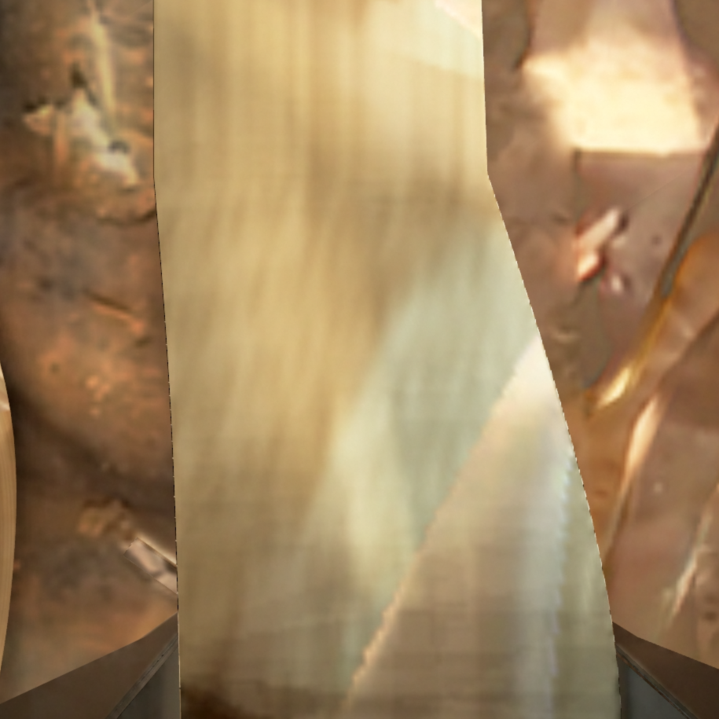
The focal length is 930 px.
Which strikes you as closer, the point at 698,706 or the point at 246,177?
the point at 698,706

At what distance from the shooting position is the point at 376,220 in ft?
0.46

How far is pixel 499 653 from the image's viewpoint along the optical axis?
0.13 m

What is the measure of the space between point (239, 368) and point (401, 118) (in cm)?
4.5

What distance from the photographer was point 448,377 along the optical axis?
5.30 inches

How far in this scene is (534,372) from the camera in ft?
0.44

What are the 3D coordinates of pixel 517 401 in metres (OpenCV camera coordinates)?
(0.023, 0.006, 0.134)

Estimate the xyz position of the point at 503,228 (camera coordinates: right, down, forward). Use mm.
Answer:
(21, -20, 139)

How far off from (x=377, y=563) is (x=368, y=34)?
0.08 m

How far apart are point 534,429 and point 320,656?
44 mm

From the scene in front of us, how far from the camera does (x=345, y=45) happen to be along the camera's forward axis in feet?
0.46

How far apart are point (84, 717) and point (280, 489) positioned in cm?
3.9

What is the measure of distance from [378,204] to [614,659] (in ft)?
0.24

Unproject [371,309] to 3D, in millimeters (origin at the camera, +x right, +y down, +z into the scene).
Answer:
(2, -7, 136)

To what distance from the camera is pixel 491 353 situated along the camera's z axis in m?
0.14

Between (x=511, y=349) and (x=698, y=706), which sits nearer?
(x=698, y=706)

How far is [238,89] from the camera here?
14.0cm

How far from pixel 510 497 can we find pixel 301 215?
52mm

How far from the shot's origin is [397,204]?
5.49 inches

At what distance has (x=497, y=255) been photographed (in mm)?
138

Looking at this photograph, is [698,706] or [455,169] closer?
[698,706]
